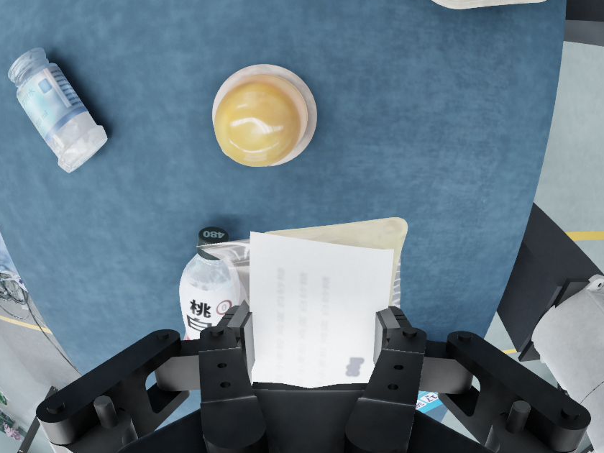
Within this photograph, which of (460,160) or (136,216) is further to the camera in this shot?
(136,216)

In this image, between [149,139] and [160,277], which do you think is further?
[160,277]

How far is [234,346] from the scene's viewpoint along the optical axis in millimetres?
100

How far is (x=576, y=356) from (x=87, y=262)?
0.655 m

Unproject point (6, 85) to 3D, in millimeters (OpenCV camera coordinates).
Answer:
(-341, -160, 259)

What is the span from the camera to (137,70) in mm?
260

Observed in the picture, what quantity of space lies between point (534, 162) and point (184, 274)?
1.220ft

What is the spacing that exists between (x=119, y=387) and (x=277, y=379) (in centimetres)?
7.3

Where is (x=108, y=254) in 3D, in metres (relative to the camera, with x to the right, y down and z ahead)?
(-0.237, 0.034, 0.368)

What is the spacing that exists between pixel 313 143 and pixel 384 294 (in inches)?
7.52

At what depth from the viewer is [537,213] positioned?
0.565 m

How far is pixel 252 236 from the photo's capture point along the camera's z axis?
5.11 inches

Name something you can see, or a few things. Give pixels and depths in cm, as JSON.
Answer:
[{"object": "jelly cup", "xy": [273, 108], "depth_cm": 22.8}, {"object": "clear water bottle", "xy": [67, 116], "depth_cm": 24.0}]

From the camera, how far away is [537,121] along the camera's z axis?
0.858 feet

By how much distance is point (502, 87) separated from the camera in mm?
250

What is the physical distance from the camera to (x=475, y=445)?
0.174ft

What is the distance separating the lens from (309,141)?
0.289 m
